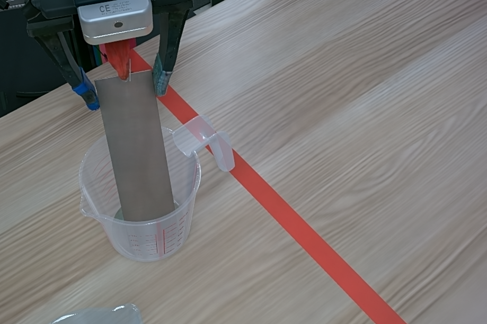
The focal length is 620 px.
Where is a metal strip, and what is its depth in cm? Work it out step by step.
Pixel: (138, 191)
Opposite edges: (106, 135), (160, 125)
Span in the image = √((160 − 106)² + (135 − 125)²) = 55 px
Physical span ≈ 4.3 cm
Distance = focal length × physical span / span in the image = 620 × 4.3 / 55 = 48.5 cm
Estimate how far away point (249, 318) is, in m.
0.508
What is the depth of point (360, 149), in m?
0.606
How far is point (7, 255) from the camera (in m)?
0.538
